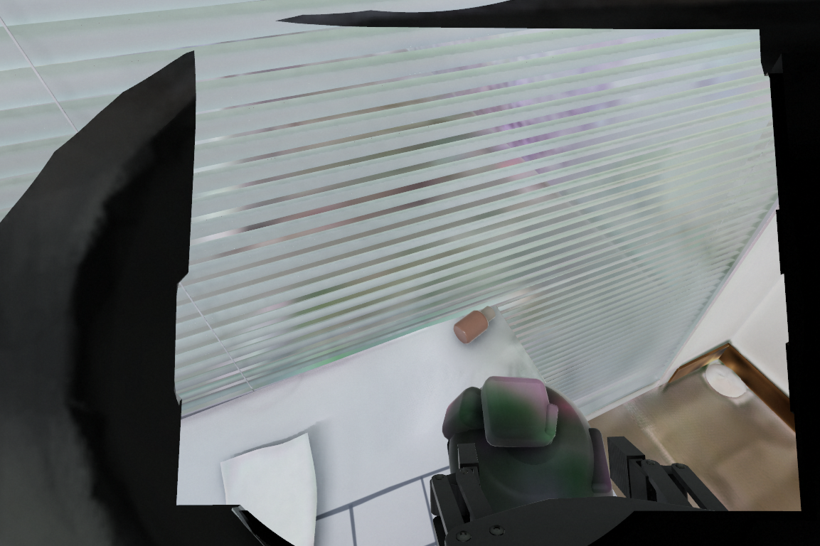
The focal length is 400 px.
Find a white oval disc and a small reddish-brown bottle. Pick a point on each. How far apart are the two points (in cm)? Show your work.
White oval disc: at (713, 373), depth ~ 124.8 cm
Small reddish-brown bottle: at (469, 321), depth ~ 49.2 cm
Difference across the image ~ 88.4 cm
Depth difference = 124.8 - 49.2 = 75.6 cm
Distance = sqrt(difference across the image**2 + depth difference**2) = sqrt(88.4**2 + 75.6**2) = 116.3 cm
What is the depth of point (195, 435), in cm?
42.4
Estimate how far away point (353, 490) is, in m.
0.383
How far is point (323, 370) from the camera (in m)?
0.478
